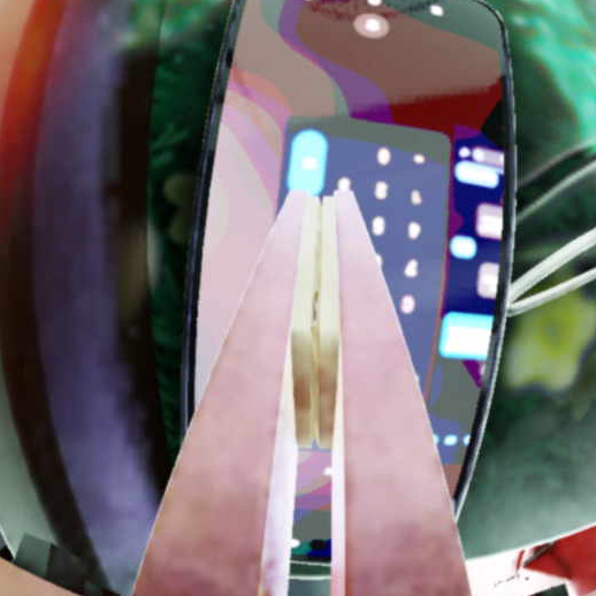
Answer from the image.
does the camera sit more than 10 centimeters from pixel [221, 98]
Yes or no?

No.

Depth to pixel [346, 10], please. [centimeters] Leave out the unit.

7.4

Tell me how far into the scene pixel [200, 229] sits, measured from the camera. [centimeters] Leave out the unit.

8.2

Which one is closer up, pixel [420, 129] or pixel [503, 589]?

pixel [420, 129]

